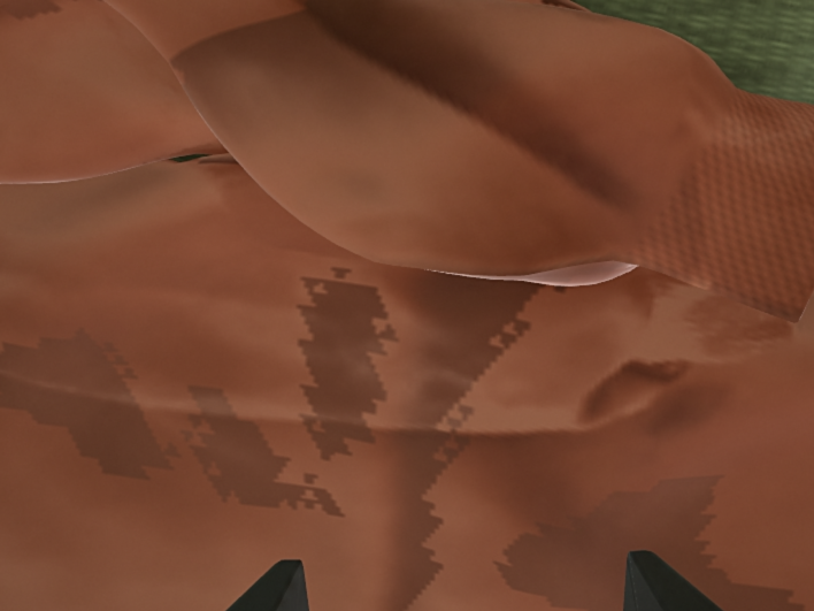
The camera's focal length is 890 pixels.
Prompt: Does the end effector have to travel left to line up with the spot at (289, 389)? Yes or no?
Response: yes

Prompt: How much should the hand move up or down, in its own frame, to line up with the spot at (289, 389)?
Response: 63 mm down

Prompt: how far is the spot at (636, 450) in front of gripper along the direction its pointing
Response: 134 mm

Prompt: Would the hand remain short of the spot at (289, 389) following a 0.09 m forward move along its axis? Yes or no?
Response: yes

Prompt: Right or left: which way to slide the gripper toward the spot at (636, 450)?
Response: right

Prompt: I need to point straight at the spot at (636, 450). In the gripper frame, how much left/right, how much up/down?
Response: 54 mm right; 67 mm down

